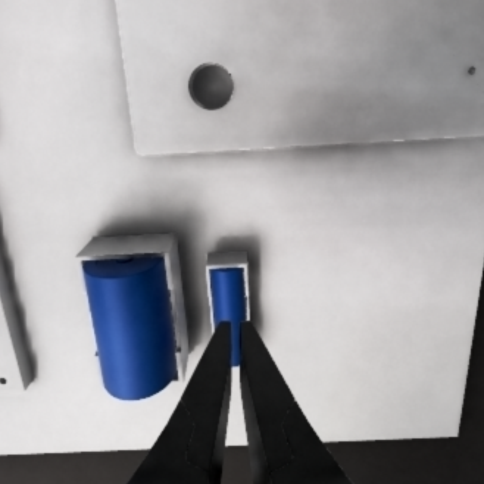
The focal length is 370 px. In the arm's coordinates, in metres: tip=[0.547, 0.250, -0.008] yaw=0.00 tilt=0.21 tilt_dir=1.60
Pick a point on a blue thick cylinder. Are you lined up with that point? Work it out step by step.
Blue thick cylinder: at (143, 321)
Going straight down, the gripper lands at: (234, 282)
Gap right in the picture ≈ -0.037 m
Gap up in the picture ≈ -0.008 m
Picture right, in the arm's axes = (cos(yaw), sin(yaw)) = (cos(0.00), sin(0.00)) = (1.000, 0.000)
Picture up, in the arm's axes = (-sin(yaw), cos(yaw)) = (0.000, 1.000)
Move = gap right * picture right + gap up * picture up = -0.037 * (1.000, 0.000) + (-0.008) * (0.000, 1.000) = (-0.037, -0.008) m
New position = tip + move = (0.547, 0.250) + (-0.037, -0.008) = (0.510, 0.242) m
Distance to move = sqrt((-0.037)^2 + (-0.008)^2) = 0.038 m
Lined up (within 0.02 m)? 0.038 >= 0.02, so no
